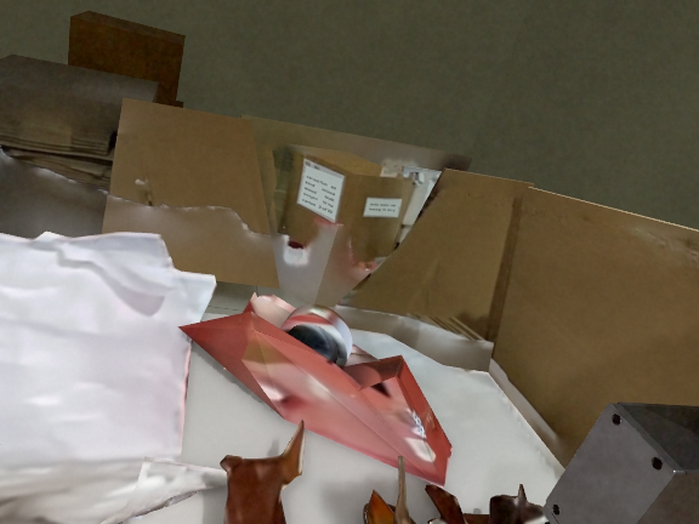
What distance separates the surface at [91, 330] from the camera?
[a] 5.6 centimeters
[b] 54.1 centimeters
[c] 11.9 centimeters
[d] 25.4 centimeters

[b]

In this picture, how far from the camera is the red angular holder at [262, 342]?
[a] 110.4 centimeters
[b] 52.3 centimeters

[b]

Compare the depth of the surface at [41, 366] and the surface at [91, 181]; which is closer to the camera?
[a] the surface at [41, 366]
[b] the surface at [91, 181]

[a]

distance from camera to the surface at [669, 420]?
[a] 27.3 centimeters
[b] 12.8 centimeters

[a]

